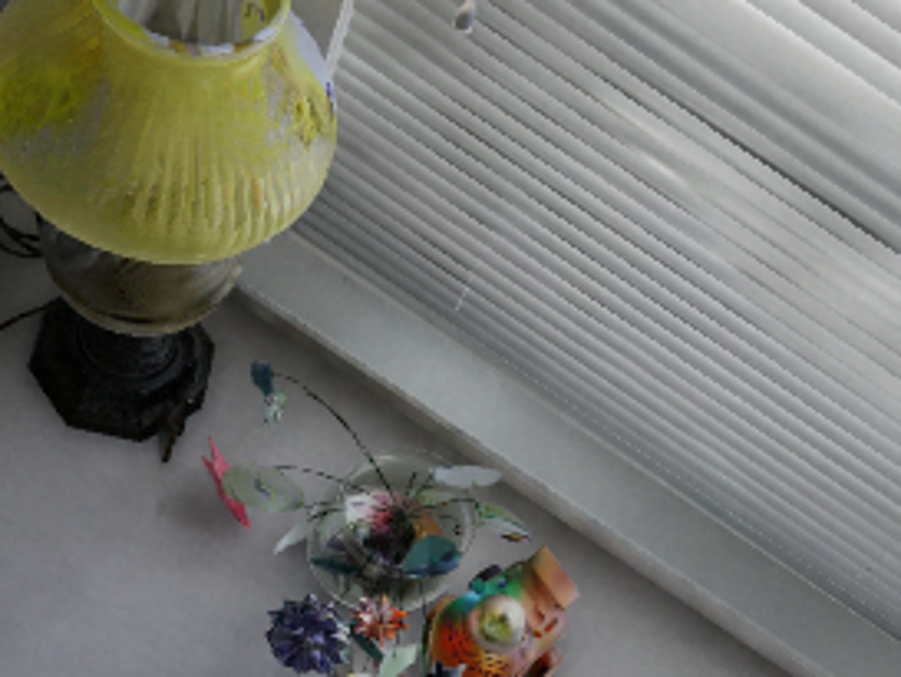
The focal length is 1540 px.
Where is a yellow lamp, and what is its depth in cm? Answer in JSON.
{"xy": [206, 160], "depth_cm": 82.3}
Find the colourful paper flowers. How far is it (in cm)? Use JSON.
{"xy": [407, 516], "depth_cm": 112.2}
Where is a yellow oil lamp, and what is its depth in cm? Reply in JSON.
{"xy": [143, 388], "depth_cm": 114.9}
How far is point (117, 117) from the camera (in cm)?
80.7
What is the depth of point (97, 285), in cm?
100.0
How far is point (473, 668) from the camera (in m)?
1.105
